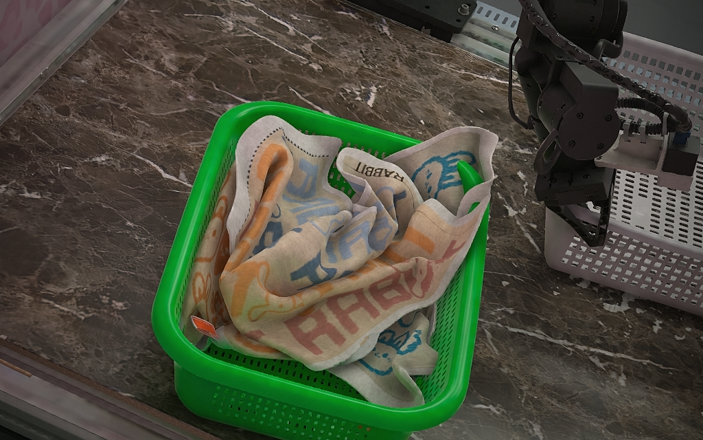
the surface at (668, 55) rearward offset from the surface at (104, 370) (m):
0.42
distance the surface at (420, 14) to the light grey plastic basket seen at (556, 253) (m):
0.42
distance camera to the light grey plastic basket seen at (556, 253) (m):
1.64
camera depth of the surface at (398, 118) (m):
1.80
